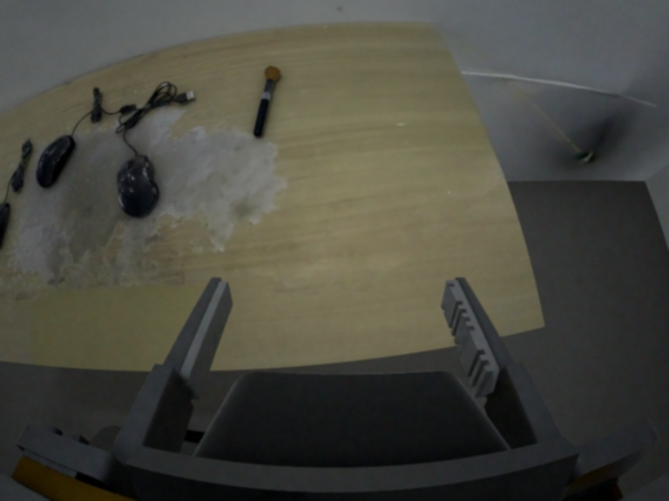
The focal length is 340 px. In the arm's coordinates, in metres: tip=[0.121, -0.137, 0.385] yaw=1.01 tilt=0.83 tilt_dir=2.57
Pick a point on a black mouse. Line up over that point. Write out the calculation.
Black mouse: at (131, 197)
Going straight down, the gripper lands at: (333, 337)
Offset right in the image ≈ -0.283 m
Offset up in the image ≈ 0.176 m
Image right, in the arm's axes = (cos(yaw), sin(yaw)) = (cos(1.01), sin(1.01)) = (0.532, 0.847)
Image up, in the arm's axes = (-sin(yaw), cos(yaw)) = (-0.847, 0.532)
Move = offset right × image right + offset up × image up = -0.283 × (0.532, 0.847) + 0.176 × (-0.847, 0.532) = (-0.300, -0.146) m
Goal = tip + move = (0.121, -0.137) + (-0.300, -0.146) = (-0.179, -0.283) m
Length of the move = √((-0.300)² + (-0.146)²) = 0.334 m
Lined up to begin with (within 0.02 m)? 0.334 ≥ 0.02, so no
